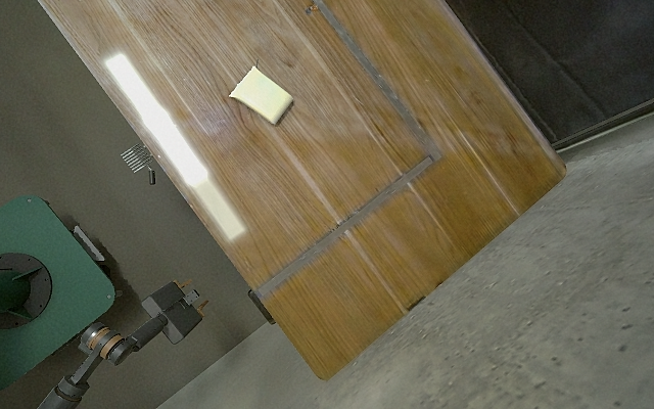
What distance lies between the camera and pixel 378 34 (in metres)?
0.77

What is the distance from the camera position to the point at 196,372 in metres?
1.44

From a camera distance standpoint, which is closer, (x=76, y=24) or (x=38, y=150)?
(x=76, y=24)

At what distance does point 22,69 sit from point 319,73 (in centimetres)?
148.9

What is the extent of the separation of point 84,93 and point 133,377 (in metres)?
1.22

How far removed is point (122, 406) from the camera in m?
1.38

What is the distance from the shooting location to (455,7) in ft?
2.66

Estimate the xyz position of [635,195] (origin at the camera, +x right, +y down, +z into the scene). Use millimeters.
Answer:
(503, -14, 560)

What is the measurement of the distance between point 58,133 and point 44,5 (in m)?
0.98

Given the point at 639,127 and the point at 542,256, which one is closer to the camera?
the point at 542,256

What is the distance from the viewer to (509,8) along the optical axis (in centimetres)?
71.7

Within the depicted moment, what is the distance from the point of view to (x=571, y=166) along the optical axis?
84.3cm

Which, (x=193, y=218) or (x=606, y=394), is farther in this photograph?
(x=193, y=218)

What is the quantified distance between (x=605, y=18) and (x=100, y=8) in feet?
3.09

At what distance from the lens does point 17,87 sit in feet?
4.74

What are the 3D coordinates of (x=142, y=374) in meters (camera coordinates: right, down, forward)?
(-0.754, 0.695, 1.402)

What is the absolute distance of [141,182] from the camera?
1.48 meters
